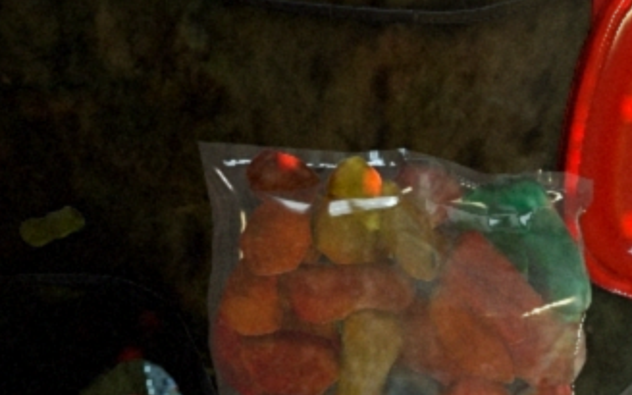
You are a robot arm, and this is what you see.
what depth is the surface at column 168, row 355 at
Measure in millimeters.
254 mm
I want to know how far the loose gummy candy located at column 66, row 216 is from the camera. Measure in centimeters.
27.6 cm
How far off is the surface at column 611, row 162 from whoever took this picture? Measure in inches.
8.5 in
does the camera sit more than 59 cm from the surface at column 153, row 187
no
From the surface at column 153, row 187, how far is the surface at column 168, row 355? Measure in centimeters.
7.8 cm
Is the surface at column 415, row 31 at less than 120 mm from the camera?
no
